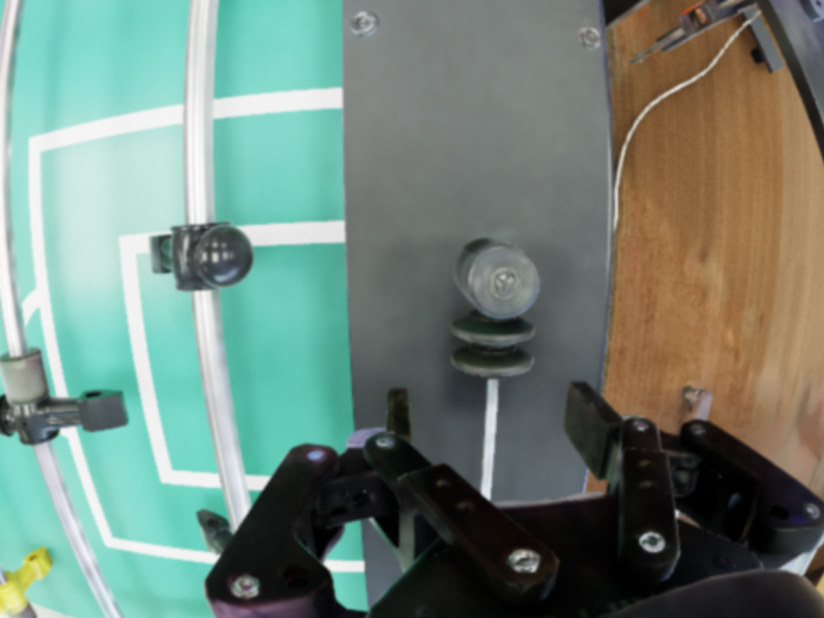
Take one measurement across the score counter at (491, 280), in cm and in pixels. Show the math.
True size ≈ 2.5 cm
Edge pixels: (471, 301), (523, 249)
Apparent size = √((523 − 471)² + (301 − 249)²) = 74 px
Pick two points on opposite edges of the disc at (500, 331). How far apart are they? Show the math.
True size ≈ 2.9 cm
Edge pixels: (452, 323), (530, 337)
Apparent size = √((530 − 452)² + (337 − 323)²) = 79 px
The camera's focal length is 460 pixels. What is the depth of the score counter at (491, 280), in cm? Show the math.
Depth = focal length × true size / apparent size = 460 × 2.5 / 74 = 15.5 cm
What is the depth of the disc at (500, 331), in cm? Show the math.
Depth = focal length × true size / apparent size = 460 × 2.9 / 79 = 16.9 cm
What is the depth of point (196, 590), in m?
0.361
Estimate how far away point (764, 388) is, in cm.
117.2
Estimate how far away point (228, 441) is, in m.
0.236
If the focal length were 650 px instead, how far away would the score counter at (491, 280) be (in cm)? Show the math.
Depth = focal length × true size / apparent size = 650 × 2.5 / 74 = 22.0 cm
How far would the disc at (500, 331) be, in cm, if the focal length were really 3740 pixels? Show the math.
Depth = focal length × true size / apparent size = 3740 × 2.9 / 79 = 137.3 cm
